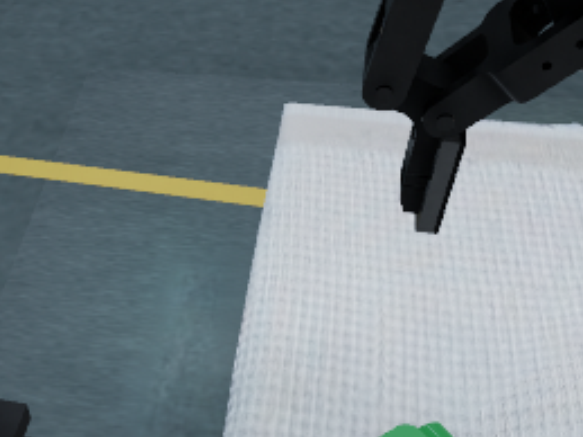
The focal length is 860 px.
Looking at the surface at x=498, y=154 and the surface at x=372, y=307, the one further back is the surface at x=498, y=154.
The Euclidean distance from the surface at x=372, y=307 to the surface at x=498, y=154 measures 22.2 cm.
Out of the surface at x=505, y=388 and the surface at x=532, y=224, closest to the camera is the surface at x=505, y=388.
As for the surface at x=516, y=136 and the surface at x=521, y=368, the farther away is the surface at x=516, y=136.
The photo places the surface at x=487, y=302 at a depth of 66.1 cm.
